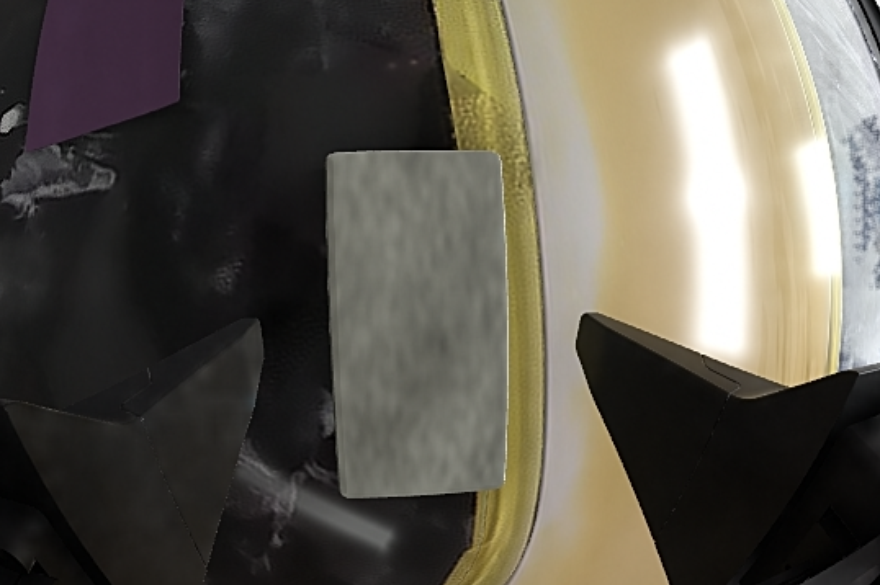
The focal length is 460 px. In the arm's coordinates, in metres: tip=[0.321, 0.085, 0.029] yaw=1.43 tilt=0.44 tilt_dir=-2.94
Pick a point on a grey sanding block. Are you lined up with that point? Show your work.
Grey sanding block: pixel (383, 254)
Where the gripper would land: (429, 330)
Error right in the picture ≈ -0.012 m
Error up in the picture ≈ 0.022 m
Picture right, in the arm's axes = (cos(yaw), sin(yaw)) = (cos(1.43), sin(1.43)) = (0.140, 0.990)
Picture up, in the arm's axes = (-sin(yaw), cos(yaw)) = (-0.990, 0.140)
Move = error right × picture right + error up × picture up = -0.012 × (0.140, 0.990) + 0.022 × (-0.990, 0.140) = (-0.023, -0.009) m
New position = tip + move = (0.321, 0.085) + (-0.023, -0.009) = (0.298, 0.076) m
Length of the move = √((-0.023)² + (-0.009)²) = 0.025 m
Lined up (within 0.02 m)? 0.025 ≥ 0.02, so no
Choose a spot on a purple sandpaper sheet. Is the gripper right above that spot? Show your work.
Purple sandpaper sheet: pixel (118, 62)
Where the gripper would land: (429, 330)
Error right in the picture ≈ -0.113 m
Error up in the picture ≈ 0.101 m
Picture right, in the arm's axes = (cos(yaw), sin(yaw)) = (cos(1.43), sin(1.43)) = (0.140, 0.990)
Picture up, in the arm's axes = (-sin(yaw), cos(yaw)) = (-0.990, 0.140)
Move = error right × picture right + error up × picture up = -0.113 × (0.140, 0.990) + 0.101 × (-0.990, 0.140) = (-0.116, -0.098) m
New position = tip + move = (0.321, 0.085) + (-0.116, -0.098) = (0.205, -0.013) m
Length of the move = √((-0.116)² + (-0.098)²) = 0.152 m
Lined up (within 0.02 m)? 0.152 ≥ 0.02, so no
